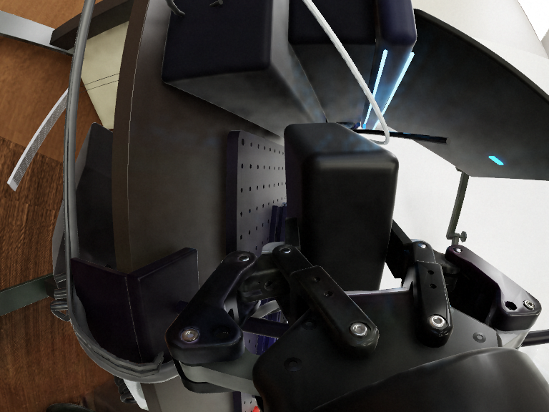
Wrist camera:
Please report the distance between the lens and the spot at pixel (36, 206). Answer in millimetres. Leave out the unit. -> 648
What's the camera's distance to the spot at pixel (415, 76), in millimetres? Leave out the unit. -> 222
Which is more close to camera, the spot at pixel (36, 382) or the spot at pixel (83, 363)? -> spot at pixel (36, 382)
I need to know which is nearer the camera, the spot at pixel (277, 158) or the spot at pixel (117, 332). -> spot at pixel (117, 332)
Calculate the distance from the spot at pixel (197, 176) to the spot at pixel (277, 158). Answer in millimetres. Leave out the unit. -> 214
how far is it the spot at pixel (83, 363) to the spot at pixel (36, 206)
Answer in millimetres. Leave out the unit. -> 651
the depth at the spot at pixel (197, 176), in millimetres? Leave out the unit. -> 224
Kindly provide the distance between the spot at pixel (117, 332) and the spot at pixel (36, 382). Answer in millimetres. Leave out the unit. -> 988
